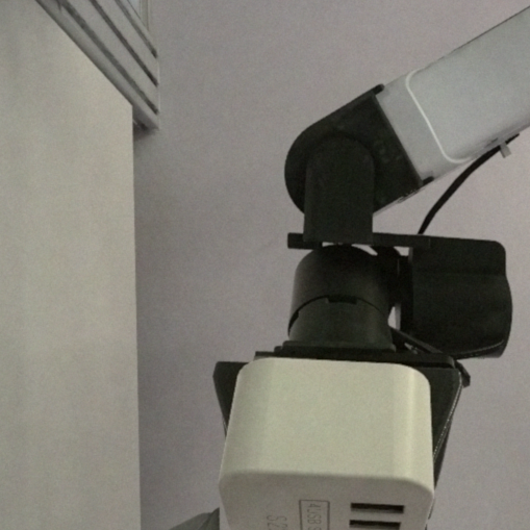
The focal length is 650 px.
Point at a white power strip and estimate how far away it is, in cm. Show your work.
Pixel: (355, 513)
Edges: (222, 504), (428, 515)
Size in pixels = sqrt((428 - 222)**2 + (515 - 504)**2) = 206 px
Physical size ~ 4.8 cm
Distance = focal length * physical size / size in pixels = 650 * 4.8 / 206 = 15.1 cm
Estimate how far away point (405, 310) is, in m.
0.365
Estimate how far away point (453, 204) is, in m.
0.667
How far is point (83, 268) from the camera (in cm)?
47.8
